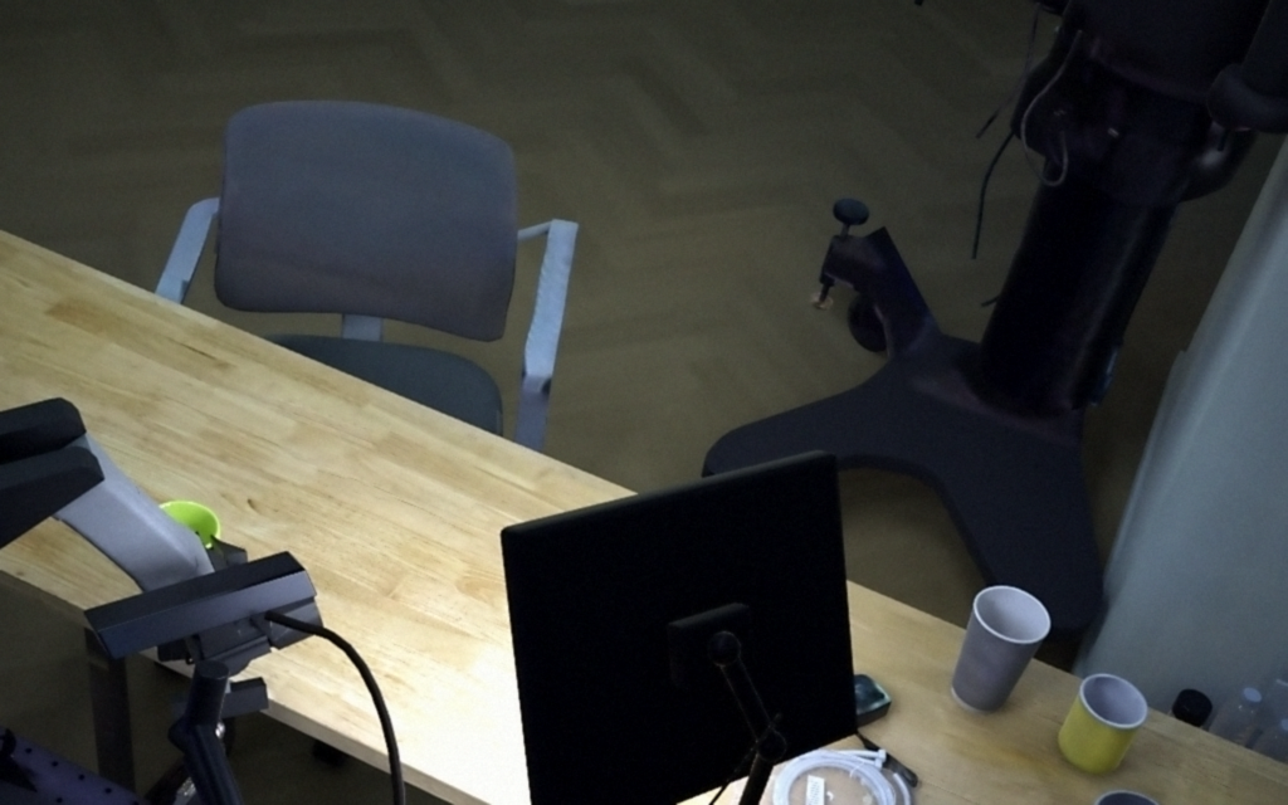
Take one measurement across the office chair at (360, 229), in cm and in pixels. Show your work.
True size ≈ 56.3 cm
Opposite edges: (221, 172), (563, 313)
Apparent size = √((563 − 221)² + (313 − 172)²) = 370 px
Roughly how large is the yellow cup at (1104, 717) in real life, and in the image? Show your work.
True size ≈ 11.0 cm
Opposite edges: (1079, 769), (1124, 680)
Apparent size = √((1124 − 1079)² + (769 − 680)²) = 100 px
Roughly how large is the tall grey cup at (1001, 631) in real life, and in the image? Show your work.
True size ≈ 15.1 cm
Opposite edges: (958, 703), (1025, 592)
Apparent size = √((1025 − 958)² + (703 − 592)²) = 130 px
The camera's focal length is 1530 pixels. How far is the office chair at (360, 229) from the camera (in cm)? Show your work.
Depth = focal length × true size / apparent size = 1530 × 56.3 / 370 = 232.8 cm
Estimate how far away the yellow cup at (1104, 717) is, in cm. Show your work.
Depth = focal length × true size / apparent size = 1530 × 11.0 / 100 = 168.3 cm
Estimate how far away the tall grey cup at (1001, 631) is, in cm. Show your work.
Depth = focal length × true size / apparent size = 1530 × 15.1 / 130 = 177.7 cm
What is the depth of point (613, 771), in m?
1.145
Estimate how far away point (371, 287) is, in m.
2.461
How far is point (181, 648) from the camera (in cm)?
150.6
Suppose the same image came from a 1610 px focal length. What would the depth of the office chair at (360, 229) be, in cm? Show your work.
Depth = focal length × true size / apparent size = 1610 × 56.3 / 370 = 245.0 cm
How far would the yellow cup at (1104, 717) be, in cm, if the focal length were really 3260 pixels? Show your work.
Depth = focal length × true size / apparent size = 3260 × 11.0 / 100 = 358.6 cm
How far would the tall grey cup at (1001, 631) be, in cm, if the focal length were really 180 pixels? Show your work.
Depth = focal length × true size / apparent size = 180 × 15.1 / 130 = 20.9 cm
